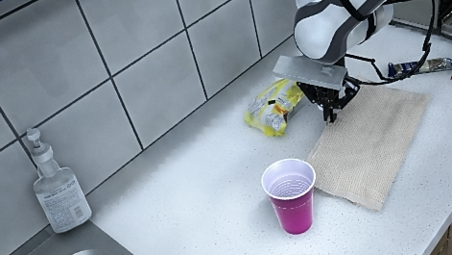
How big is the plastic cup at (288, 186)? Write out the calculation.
Real size ≈ 13.2 cm
Edges: (288, 158), (288, 232)
Size in pixels = 232 - 158 = 74 px
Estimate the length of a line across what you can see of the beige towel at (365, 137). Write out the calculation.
Real size ≈ 17.2 cm
Edges: (327, 120), (404, 155)
Size in pixels = √((404 - 327)² + (155 - 120)²) = 85 px
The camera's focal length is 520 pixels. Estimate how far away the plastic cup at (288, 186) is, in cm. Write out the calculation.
Depth = focal length · real size / size in pixels = 520 · 13.2 / 74 = 92.8 cm
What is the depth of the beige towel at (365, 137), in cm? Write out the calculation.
Depth = focal length · real size / size in pixels = 520 · 17.2 / 85 = 105.2 cm
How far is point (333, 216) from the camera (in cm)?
94.4
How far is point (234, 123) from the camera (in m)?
1.182
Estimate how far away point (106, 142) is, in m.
1.060
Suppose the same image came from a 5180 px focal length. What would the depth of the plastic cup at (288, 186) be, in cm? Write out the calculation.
Depth = focal length · real size / size in pixels = 5180 · 13.2 / 74 = 924.0 cm
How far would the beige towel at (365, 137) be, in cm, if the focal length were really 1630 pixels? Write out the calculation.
Depth = focal length · real size / size in pixels = 1630 · 17.2 / 85 = 329.8 cm
